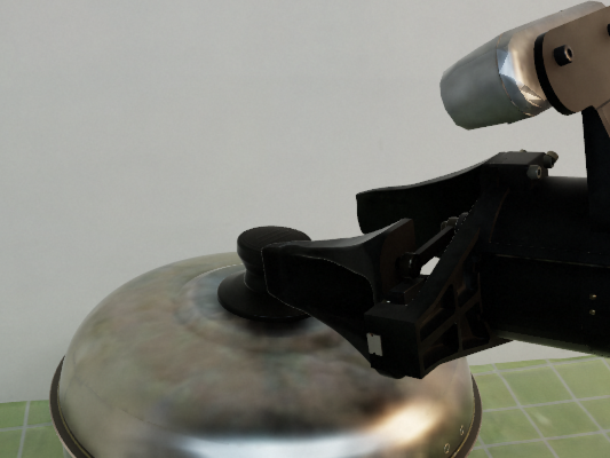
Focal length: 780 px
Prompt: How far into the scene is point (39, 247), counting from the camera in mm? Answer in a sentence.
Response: It's about 561 millimeters away.

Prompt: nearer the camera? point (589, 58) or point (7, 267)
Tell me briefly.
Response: Point (589, 58), it seems.

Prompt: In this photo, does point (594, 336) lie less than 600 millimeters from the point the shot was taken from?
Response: Yes.

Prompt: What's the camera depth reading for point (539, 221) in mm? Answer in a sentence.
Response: It's 255 millimeters away.

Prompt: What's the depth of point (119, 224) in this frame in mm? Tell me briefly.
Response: About 562 millimeters.

